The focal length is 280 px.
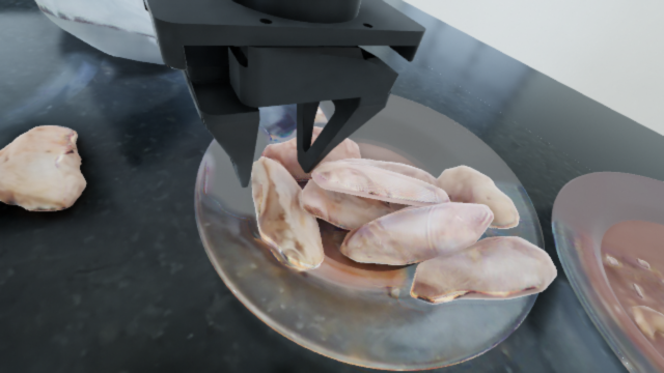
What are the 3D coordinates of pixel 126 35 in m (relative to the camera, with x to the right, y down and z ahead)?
(-0.170, -0.125, 0.236)

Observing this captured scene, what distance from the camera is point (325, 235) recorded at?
189 mm

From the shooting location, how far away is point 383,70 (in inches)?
4.91

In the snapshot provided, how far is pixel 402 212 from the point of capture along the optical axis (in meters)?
0.185

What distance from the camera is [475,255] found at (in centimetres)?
16.3

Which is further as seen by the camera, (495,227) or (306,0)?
(495,227)

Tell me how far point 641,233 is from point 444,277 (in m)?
0.204

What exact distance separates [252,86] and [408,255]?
12.5 cm

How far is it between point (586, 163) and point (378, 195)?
0.276m

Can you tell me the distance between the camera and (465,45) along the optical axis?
48.3 cm

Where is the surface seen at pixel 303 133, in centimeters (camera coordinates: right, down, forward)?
(-1.8, -3.4, 18.1)

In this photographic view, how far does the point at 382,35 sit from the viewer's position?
0.360 ft

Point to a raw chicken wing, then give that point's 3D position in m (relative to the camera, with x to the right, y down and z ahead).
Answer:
(433, 225), at (0.061, 0.023, 0.172)

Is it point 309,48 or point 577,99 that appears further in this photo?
point 577,99

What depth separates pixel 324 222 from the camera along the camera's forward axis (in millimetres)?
196

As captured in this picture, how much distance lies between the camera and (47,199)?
175mm

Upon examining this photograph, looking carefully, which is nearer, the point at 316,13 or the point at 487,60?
the point at 316,13

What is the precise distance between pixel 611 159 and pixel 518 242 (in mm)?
260
